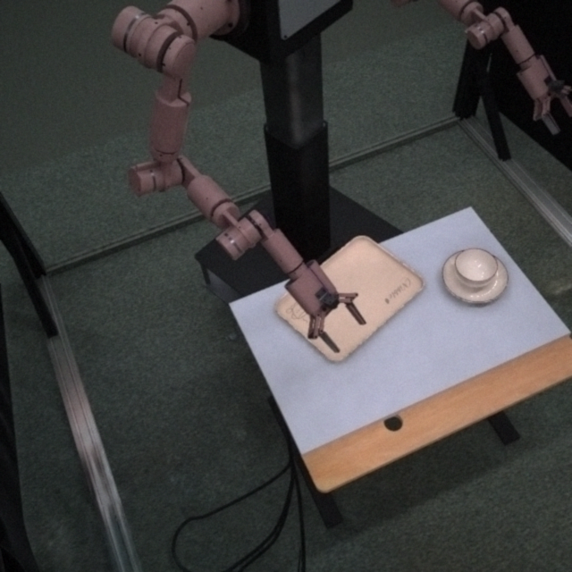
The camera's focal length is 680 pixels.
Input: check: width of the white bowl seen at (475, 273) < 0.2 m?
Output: yes
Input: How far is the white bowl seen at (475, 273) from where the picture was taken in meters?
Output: approximately 1.94 m
